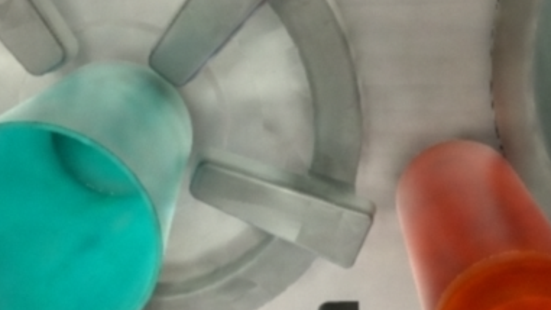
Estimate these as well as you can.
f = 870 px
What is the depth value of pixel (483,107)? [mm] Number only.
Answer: 239
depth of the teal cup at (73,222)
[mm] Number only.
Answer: 221
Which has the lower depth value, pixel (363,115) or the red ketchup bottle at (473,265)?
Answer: red ketchup bottle at (473,265)
